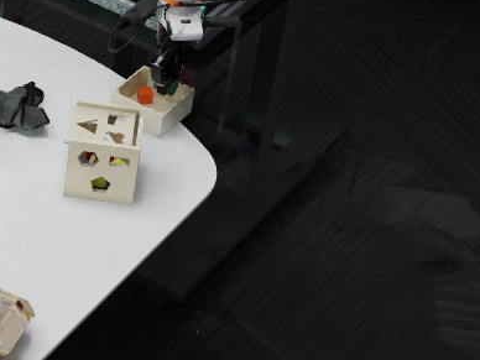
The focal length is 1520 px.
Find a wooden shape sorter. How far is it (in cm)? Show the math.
Position in the image: (77, 176)
Opposite edges: (94, 200), (108, 102)
Apparent size = √((108 - 94)² + (200 - 102)²) = 99 px
Actual size ≈ 19.7 cm
Distance from the camera = focal length × actual size / apparent size = 1520 × 19.7 / 99 = 302.5 cm
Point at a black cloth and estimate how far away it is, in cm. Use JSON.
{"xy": [8, 104], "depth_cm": 316.1}
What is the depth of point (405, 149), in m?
4.579
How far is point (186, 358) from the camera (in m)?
3.762
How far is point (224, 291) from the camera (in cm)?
397.5
